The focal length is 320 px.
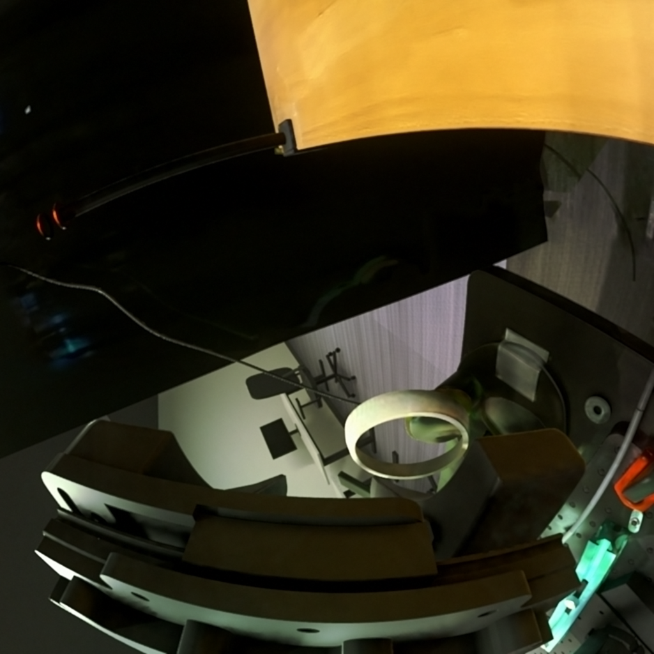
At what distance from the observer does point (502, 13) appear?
3.46 inches

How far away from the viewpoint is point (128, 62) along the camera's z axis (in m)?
0.318

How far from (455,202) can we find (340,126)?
0.514m

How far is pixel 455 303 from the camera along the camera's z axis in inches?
59.07

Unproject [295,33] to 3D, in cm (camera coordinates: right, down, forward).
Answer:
(-3.7, -34.1, 25.9)

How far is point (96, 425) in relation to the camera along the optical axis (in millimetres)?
46

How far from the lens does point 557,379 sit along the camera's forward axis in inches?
6.89

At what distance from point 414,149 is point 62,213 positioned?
0.662 meters

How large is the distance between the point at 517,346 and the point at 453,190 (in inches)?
24.15

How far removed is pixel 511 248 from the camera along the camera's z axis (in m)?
0.805

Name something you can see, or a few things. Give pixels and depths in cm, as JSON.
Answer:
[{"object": "washer", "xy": [599, 400], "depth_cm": 14.4}, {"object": "white ring", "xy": [426, 413], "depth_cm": 18.6}]

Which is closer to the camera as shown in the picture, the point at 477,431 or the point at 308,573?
the point at 308,573

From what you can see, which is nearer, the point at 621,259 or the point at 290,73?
the point at 290,73

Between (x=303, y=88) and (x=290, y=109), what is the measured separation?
0.058 m

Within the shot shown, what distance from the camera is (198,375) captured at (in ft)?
1.841

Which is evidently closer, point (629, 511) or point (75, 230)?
point (629, 511)

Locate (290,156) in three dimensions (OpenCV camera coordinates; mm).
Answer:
(-64, -305, 512)

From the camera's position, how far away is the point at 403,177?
0.623m
